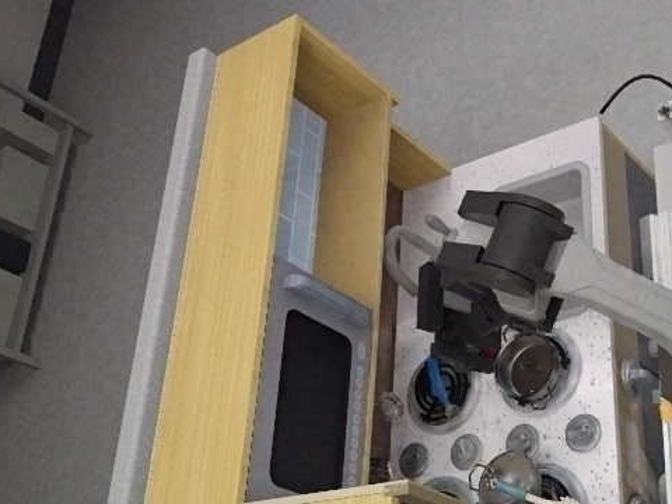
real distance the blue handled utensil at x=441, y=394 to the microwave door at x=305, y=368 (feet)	1.1
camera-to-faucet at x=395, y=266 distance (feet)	4.7
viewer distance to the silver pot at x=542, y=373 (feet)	4.6
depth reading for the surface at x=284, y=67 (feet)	4.4
